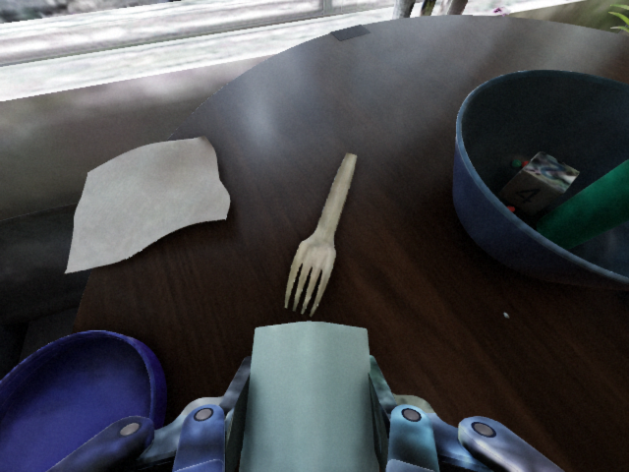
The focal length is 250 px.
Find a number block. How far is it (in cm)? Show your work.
Pixel: (543, 168)
Opposite edges: (523, 167), (555, 199)
Apparent span = √((555 − 523)² + (199 − 167)²) = 45 px
Real span ≈ 3.2 cm
Depth = focal length × real span ÷ apparent span = 250 × 3.2 ÷ 45 = 17.8 cm
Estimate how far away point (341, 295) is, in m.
0.18
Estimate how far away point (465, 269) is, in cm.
18.5
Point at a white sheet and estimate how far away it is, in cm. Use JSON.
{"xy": [141, 207], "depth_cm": 20.6}
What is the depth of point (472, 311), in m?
0.17
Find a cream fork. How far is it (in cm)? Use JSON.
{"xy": [323, 238], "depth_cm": 19.0}
